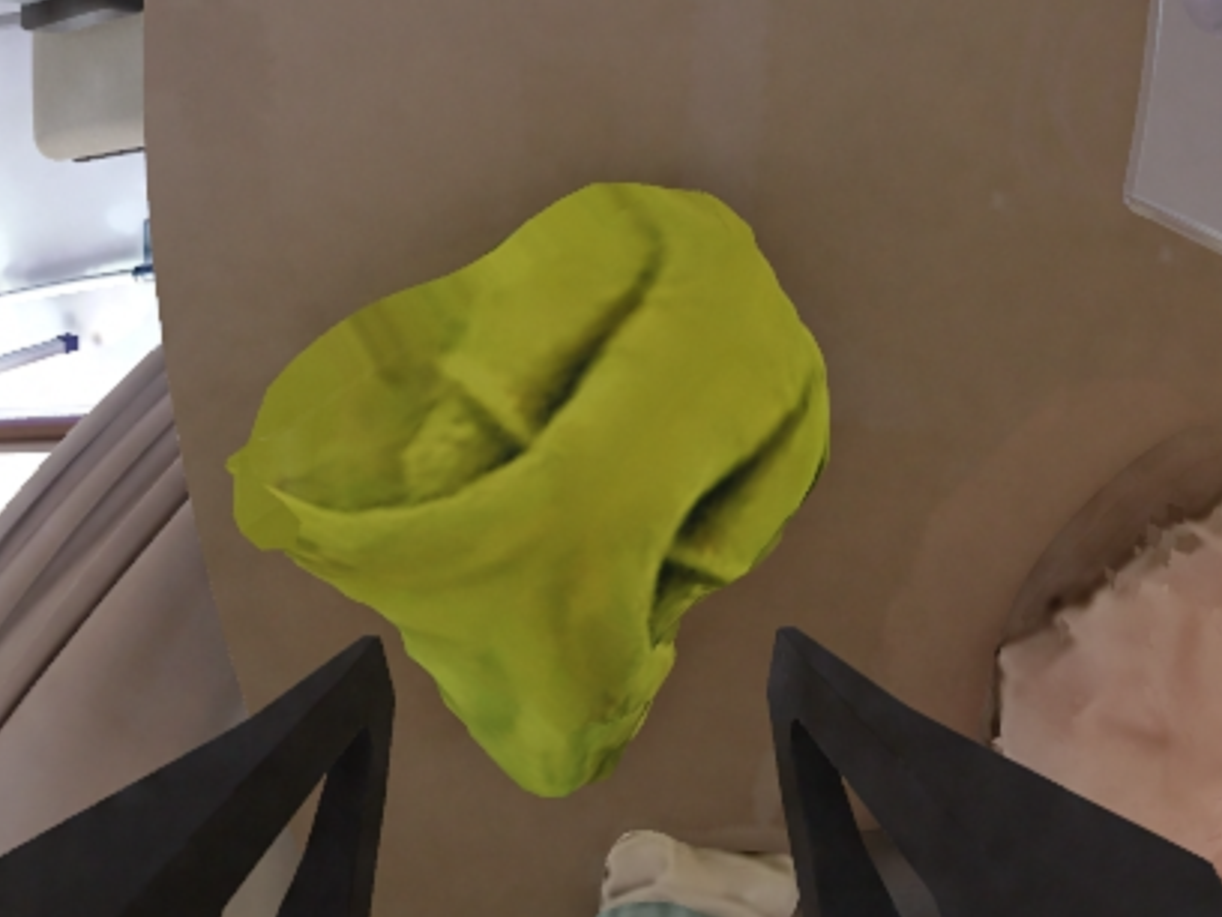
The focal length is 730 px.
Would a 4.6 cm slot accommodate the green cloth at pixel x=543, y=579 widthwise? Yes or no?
No.
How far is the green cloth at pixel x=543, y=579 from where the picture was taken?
It's 6.2 in away.
